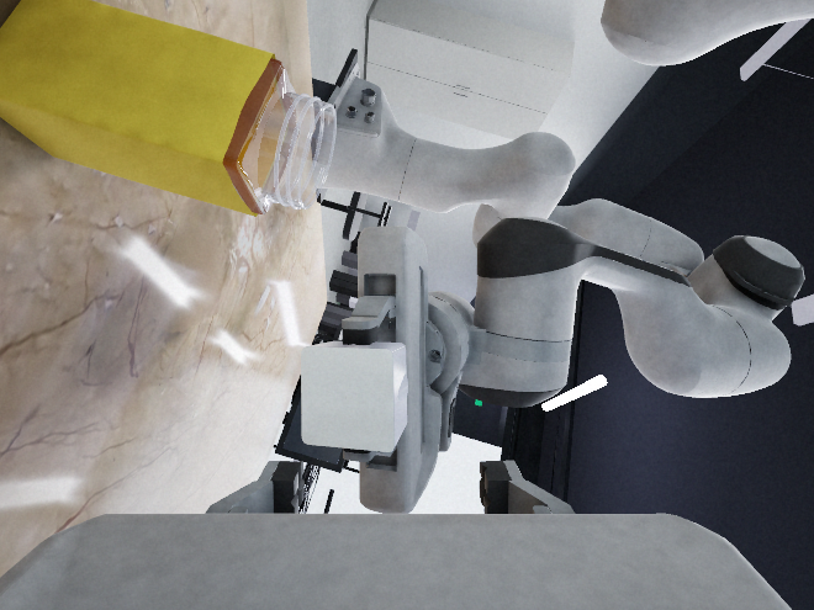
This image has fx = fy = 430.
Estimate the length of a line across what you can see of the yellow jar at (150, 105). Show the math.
Real span ≈ 7.4 cm
Opposite edges: (128, 179), (175, 24)
Apparent span = √((175 - 128)² + (179 - 24)²) = 162 px
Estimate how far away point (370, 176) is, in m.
0.68
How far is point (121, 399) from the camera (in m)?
0.34
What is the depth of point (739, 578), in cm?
11.1
